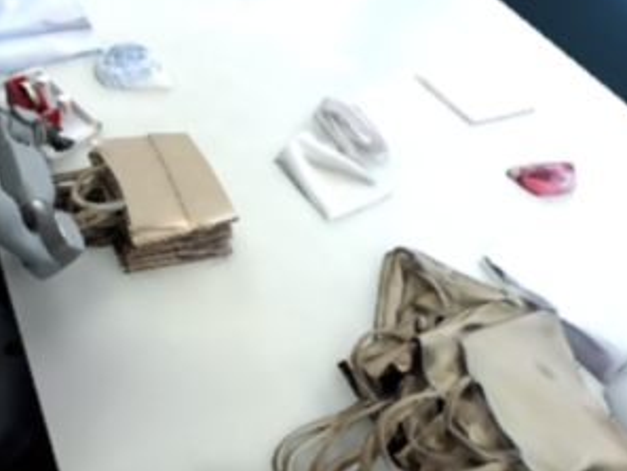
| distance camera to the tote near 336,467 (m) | 1.32 |
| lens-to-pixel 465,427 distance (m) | 1.35 |
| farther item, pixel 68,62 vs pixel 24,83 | pixel 68,62 |
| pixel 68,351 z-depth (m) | 1.37 |
